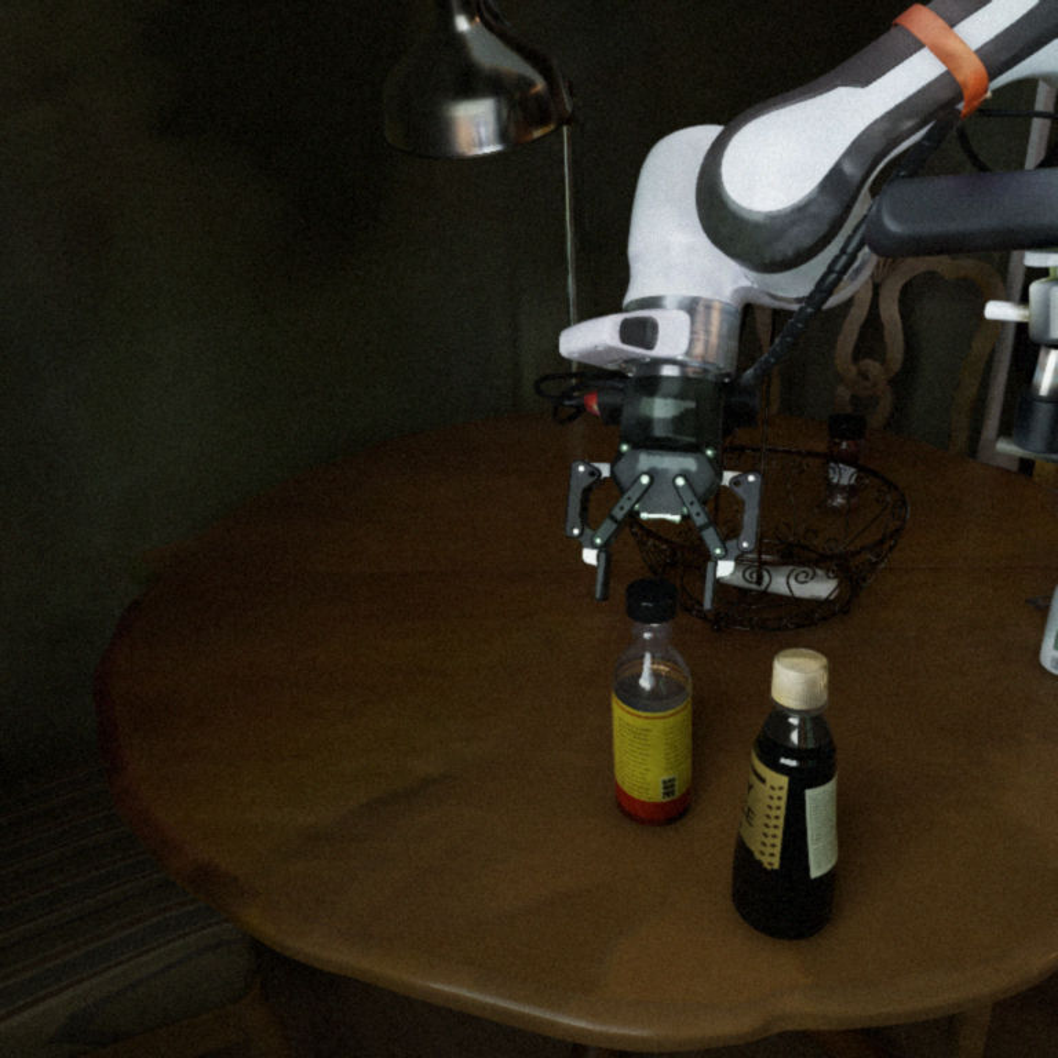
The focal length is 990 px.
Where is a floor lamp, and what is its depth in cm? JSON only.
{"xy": [471, 69], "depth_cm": 97.9}
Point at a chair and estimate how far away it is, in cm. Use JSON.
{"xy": [885, 270], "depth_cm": 195.3}
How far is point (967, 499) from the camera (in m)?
1.315
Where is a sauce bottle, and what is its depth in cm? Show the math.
Location: (639, 754)
Endpoints: (613, 723), (691, 723)
Size in the image = 691 - 613 = 78 px
True size ~ 6.0 cm
Distance from the camera = focal length * true size / size in the image = 990 * 6.0 / 78 = 76.2 cm
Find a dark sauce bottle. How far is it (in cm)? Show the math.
Location: (803, 846)
Endpoints: (741, 813), (835, 820)
Size in the image = sqrt((835 - 741)**2 + (820 - 813)**2) = 94 px
True size ~ 6.1 cm
Distance from the camera = focal length * true size / size in the image = 990 * 6.1 / 94 = 64.2 cm
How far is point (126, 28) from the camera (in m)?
1.220
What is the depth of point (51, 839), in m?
1.207
